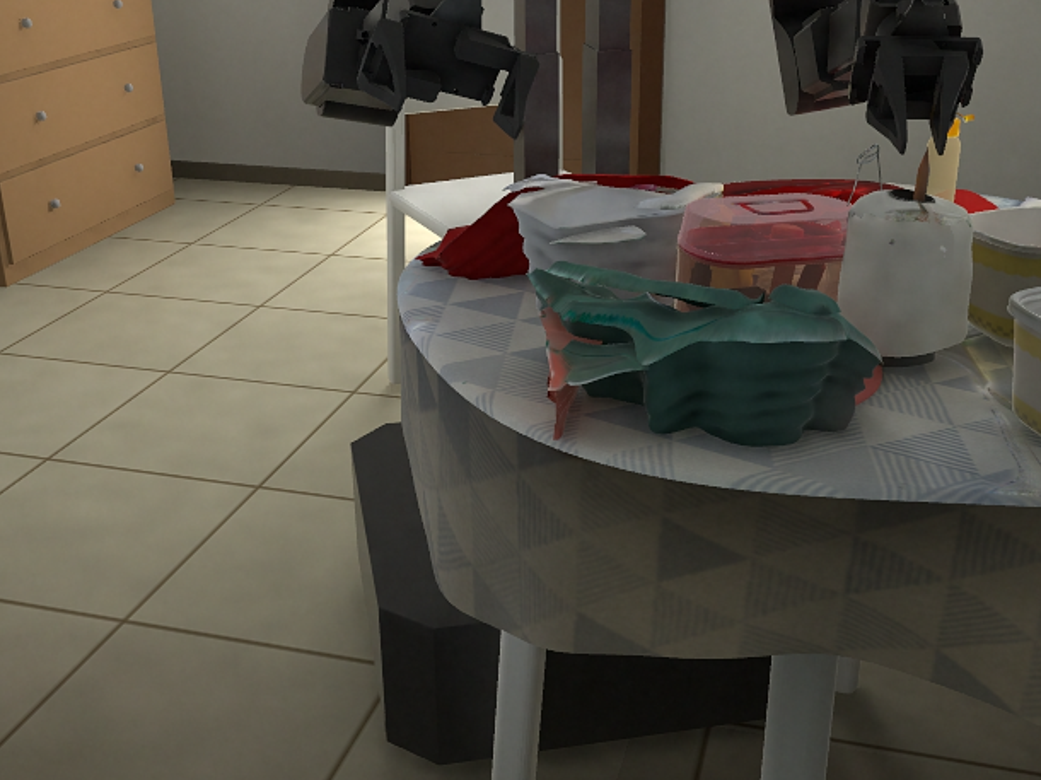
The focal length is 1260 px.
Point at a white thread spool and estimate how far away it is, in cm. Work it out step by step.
Location: (920, 244)
Endpoints: (839, 272), (970, 285)
Apparent span = √((970 − 839)² + (285 − 272)²) = 132 px
True span ≈ 10.1 cm
Depth = focal length × true span / apparent span = 1260 × 10.1 / 132 = 96.4 cm
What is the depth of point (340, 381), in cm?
284.6
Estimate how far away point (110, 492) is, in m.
2.366
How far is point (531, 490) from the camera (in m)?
0.956
